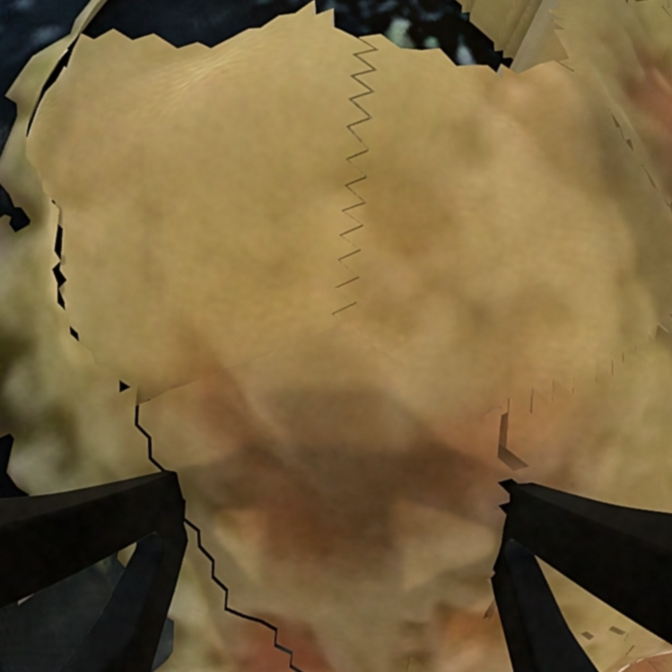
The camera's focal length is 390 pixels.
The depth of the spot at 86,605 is 63 mm.
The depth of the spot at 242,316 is 62 mm.
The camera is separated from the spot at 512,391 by 66 mm.
